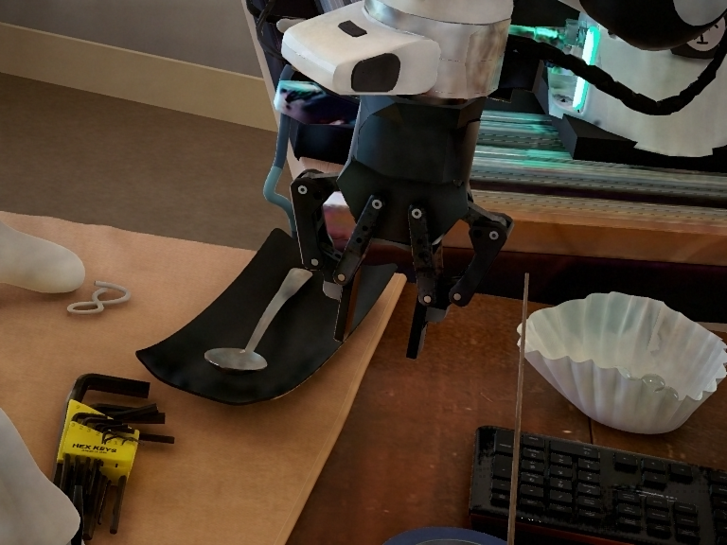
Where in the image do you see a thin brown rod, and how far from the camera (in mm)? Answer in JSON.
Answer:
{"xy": [513, 483], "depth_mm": 1074}

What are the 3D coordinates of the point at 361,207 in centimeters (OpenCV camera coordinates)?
(-0.1, -4.0, 140.6)

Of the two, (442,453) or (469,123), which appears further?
(442,453)

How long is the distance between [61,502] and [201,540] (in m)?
0.14

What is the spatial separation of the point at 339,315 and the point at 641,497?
0.25 metres

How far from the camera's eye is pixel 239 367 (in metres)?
1.57

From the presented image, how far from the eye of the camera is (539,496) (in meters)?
1.48

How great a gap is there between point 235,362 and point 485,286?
369 mm

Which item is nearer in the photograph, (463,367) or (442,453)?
(442,453)

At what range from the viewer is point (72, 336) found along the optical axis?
5.307ft

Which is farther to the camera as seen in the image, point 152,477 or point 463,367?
point 463,367

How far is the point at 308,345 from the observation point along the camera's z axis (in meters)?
1.65

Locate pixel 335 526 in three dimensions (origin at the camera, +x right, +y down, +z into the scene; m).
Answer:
(-0.018, 0.163, 1.459)

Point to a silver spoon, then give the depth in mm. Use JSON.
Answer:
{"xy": [222, 360], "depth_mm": 1576}

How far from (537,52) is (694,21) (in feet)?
0.46

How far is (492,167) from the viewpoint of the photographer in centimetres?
185.4

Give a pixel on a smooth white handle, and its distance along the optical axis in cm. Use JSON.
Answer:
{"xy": [57, 272], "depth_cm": 164.6}

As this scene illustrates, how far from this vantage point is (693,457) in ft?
5.30

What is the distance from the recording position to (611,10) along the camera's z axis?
4.274 feet

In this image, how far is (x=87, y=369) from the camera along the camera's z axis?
157.8 centimetres
